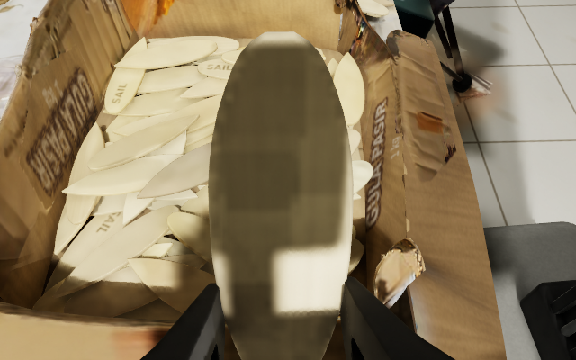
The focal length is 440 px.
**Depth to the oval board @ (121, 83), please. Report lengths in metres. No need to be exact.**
~0.45 m

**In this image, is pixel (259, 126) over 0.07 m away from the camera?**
Yep

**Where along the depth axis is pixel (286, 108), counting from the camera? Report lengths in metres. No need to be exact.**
~0.09 m

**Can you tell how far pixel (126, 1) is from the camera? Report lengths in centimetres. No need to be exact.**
~46 cm

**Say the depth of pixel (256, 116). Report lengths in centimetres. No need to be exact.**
~9 cm

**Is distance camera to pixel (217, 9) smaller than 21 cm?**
Nope

